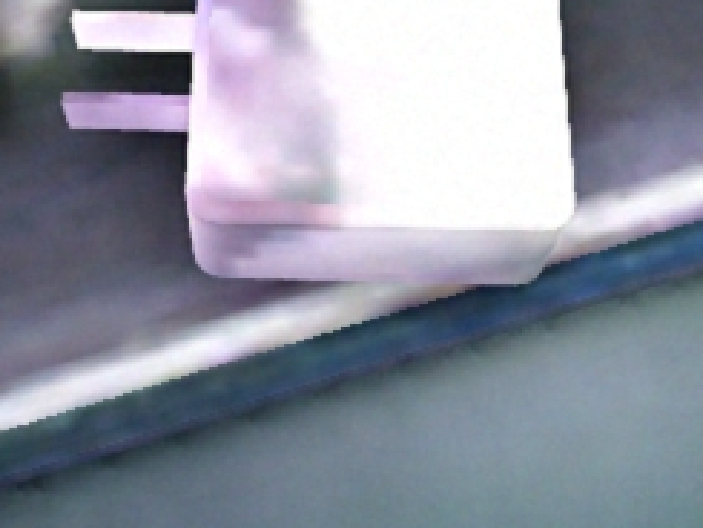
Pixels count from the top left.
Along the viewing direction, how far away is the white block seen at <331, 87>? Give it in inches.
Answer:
5.4 inches
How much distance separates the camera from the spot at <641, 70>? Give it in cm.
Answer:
16.3 centimeters
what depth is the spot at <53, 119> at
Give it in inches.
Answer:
6.1 inches
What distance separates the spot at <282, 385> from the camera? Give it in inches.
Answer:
5.7 inches
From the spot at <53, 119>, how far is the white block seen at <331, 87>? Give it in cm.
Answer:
4.2 centimeters
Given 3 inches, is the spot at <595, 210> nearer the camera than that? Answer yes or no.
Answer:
no
